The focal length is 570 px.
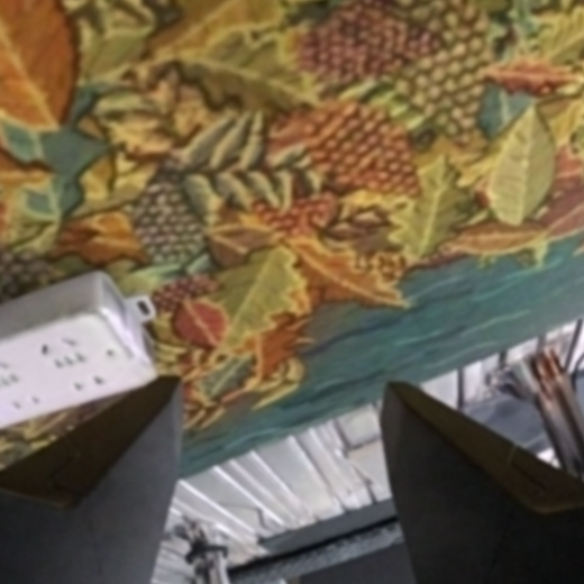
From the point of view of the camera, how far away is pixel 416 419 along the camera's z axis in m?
0.088

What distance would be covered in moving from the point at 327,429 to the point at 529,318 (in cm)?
20.2

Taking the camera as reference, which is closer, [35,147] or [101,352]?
[35,147]

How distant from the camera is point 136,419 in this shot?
0.080 m

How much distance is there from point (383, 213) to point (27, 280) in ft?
0.636

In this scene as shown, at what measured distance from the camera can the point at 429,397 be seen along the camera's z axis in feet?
0.320

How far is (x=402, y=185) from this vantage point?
297 mm

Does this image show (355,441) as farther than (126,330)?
Yes

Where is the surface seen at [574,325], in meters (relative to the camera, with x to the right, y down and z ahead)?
(0.252, 0.021, 0.465)

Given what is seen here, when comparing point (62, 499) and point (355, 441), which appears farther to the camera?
point (355, 441)

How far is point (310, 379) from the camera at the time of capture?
421 millimetres

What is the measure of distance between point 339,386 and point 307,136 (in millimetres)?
236

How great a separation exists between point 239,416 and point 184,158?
0.802 ft

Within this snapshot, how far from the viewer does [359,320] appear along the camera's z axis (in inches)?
14.96

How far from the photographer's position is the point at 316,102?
0.246 m

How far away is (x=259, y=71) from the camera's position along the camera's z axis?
22.8cm

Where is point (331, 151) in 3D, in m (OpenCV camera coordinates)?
(0.019, -0.068, 0.269)
